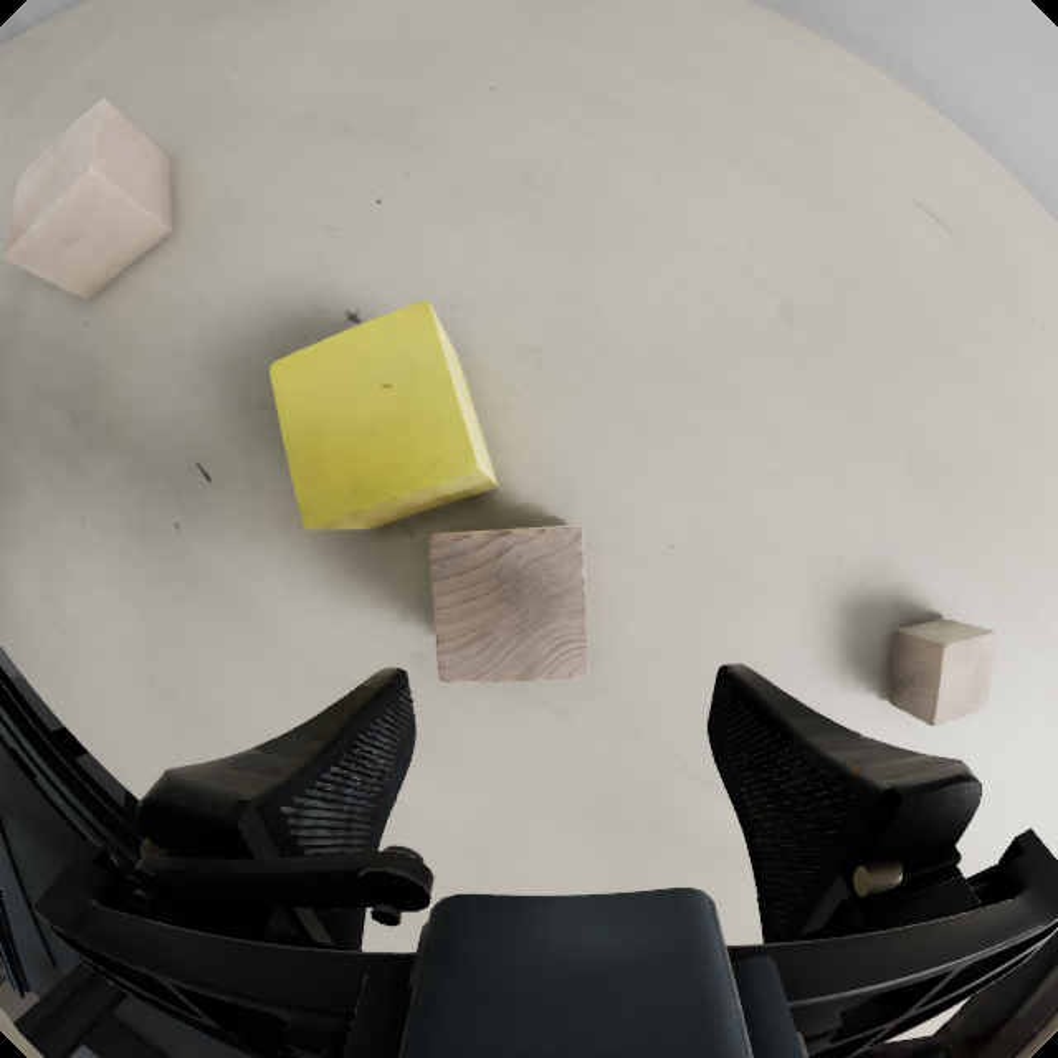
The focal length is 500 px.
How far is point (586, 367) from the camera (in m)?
0.206
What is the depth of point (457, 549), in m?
0.158
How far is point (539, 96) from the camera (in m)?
0.206
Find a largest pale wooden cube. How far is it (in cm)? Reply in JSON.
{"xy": [80, 237], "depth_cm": 16.9}
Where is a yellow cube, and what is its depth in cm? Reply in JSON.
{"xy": [404, 404], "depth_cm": 14.8}
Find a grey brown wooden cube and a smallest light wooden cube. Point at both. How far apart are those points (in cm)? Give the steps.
Grey brown wooden cube: pixel (500, 581), depth ≈ 15.7 cm
Smallest light wooden cube: pixel (941, 655), depth ≈ 16.2 cm
Offset across the image ≈ 19.2 cm
Depth offset = 16.2 - 15.7 = 0.5 cm
Total distance = √(offset across the image² + depth offset²) = √(19.2² + 0.5²) = 19.2 cm
